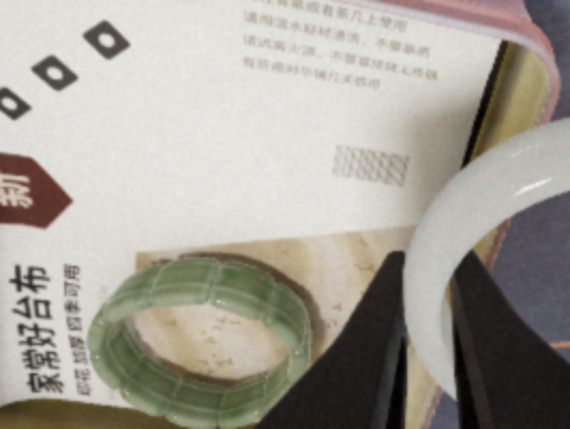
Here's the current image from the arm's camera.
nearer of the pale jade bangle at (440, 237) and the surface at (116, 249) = The pale jade bangle at (440, 237).
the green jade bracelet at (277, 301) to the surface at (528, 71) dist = 11.3cm.
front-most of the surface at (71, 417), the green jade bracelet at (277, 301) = The green jade bracelet at (277, 301).
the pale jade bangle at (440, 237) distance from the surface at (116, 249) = 14.0cm.
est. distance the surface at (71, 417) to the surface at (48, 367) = 2.3cm.
